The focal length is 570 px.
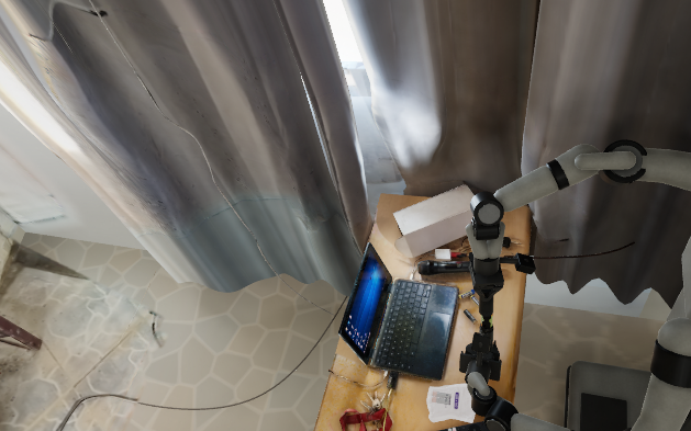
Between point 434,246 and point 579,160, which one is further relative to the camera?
point 434,246

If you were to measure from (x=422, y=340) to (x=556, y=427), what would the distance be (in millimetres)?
500

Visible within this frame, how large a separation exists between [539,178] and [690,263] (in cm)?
34.8

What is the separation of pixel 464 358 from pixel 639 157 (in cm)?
63.6

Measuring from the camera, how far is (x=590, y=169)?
1154 millimetres

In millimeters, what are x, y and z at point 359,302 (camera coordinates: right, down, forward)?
(41, 245, 1613)

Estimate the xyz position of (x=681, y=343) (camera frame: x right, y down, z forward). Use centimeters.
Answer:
(59.6, 22.8, 101.3)

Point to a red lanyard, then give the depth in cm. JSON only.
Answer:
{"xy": [363, 418], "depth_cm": 158.0}

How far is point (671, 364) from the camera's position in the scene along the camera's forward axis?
1.026 m

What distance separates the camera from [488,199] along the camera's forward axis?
1.205 m

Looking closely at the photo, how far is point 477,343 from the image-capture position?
138.7 cm

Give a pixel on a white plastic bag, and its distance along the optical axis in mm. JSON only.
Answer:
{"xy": [453, 404], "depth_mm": 1536}

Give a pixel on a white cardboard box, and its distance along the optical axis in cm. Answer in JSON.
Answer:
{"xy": [419, 233], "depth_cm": 180.6}

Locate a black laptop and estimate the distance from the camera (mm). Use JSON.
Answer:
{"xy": [413, 332], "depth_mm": 1685}

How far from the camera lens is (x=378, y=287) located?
1720mm

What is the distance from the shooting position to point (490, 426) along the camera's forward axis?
1297mm

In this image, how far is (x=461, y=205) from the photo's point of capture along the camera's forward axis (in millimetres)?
1821

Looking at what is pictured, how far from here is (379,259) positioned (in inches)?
67.93

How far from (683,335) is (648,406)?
164mm

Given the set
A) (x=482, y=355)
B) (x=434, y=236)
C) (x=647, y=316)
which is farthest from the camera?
(x=647, y=316)

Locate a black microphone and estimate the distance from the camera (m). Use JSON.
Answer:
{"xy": [427, 270], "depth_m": 1.766}
